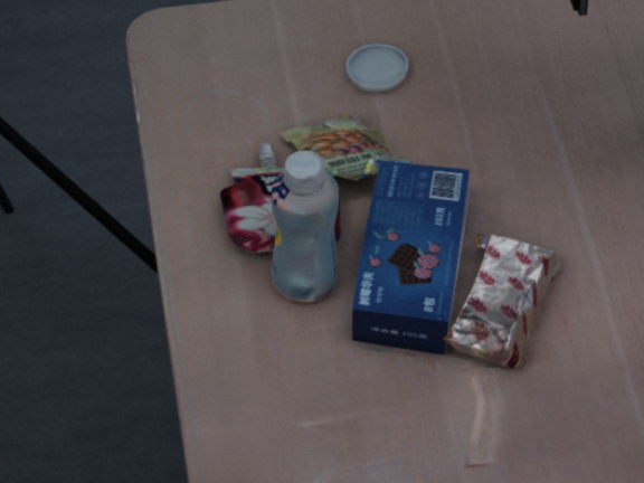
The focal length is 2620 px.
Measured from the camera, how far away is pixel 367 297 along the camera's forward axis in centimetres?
263.9

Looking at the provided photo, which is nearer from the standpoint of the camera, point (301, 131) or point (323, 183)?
point (323, 183)

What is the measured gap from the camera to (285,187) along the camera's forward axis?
2609 millimetres

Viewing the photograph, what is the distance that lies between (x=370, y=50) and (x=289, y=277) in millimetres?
380

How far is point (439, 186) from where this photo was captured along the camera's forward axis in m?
2.74

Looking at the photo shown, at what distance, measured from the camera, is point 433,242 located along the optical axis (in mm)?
2689

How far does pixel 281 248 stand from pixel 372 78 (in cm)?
33.3

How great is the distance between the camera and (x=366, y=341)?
8.735 feet

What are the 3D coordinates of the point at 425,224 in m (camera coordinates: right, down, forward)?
(0.107, -0.018, 2.706)

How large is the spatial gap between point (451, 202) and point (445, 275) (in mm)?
101

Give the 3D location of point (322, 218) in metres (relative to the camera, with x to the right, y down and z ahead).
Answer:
(0.001, -0.023, 2.611)

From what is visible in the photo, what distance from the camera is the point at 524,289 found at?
266.6cm

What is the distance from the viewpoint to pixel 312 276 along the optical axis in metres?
2.67

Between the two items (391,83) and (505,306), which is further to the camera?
(391,83)

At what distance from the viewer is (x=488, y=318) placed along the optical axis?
263.9cm

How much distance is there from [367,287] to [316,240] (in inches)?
2.77
